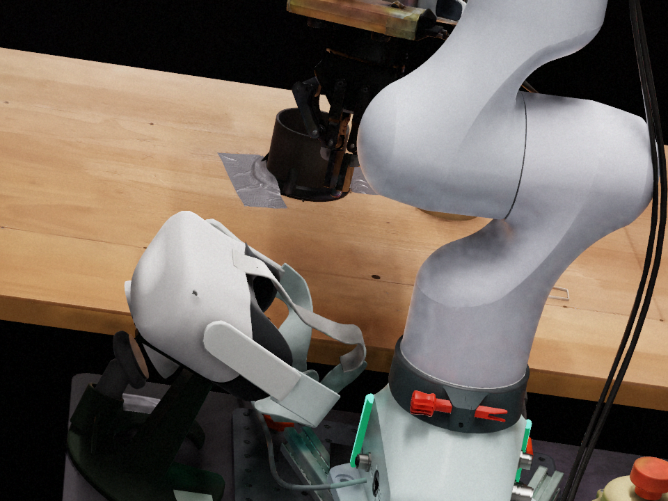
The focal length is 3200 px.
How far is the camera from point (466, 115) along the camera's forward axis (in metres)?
2.611

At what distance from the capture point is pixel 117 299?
121.97 inches

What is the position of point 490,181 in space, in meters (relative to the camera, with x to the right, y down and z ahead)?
(0.128, -0.057, 2.631)

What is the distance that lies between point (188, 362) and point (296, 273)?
0.196 metres

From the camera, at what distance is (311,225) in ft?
10.927

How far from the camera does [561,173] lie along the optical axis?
263.7 cm

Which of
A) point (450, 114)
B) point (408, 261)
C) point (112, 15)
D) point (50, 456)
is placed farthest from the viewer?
point (50, 456)

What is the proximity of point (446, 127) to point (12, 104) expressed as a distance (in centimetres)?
94.8

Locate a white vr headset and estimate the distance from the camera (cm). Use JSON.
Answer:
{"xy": [192, 322], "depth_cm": 270.5}

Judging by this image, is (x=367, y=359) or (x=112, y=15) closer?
(x=367, y=359)

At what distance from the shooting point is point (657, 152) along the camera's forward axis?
267.6 centimetres

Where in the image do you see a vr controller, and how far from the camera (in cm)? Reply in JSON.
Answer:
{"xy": [126, 360], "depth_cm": 285.9}

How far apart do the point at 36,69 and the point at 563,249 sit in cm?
104.2

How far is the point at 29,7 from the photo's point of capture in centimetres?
384.7

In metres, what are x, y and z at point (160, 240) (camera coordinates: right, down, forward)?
(-0.151, -0.009, 2.785)

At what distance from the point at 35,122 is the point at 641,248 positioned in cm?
66.3

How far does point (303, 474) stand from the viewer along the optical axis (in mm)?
2857

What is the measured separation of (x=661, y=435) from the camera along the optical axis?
3.782m

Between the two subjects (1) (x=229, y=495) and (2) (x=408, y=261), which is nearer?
(1) (x=229, y=495)
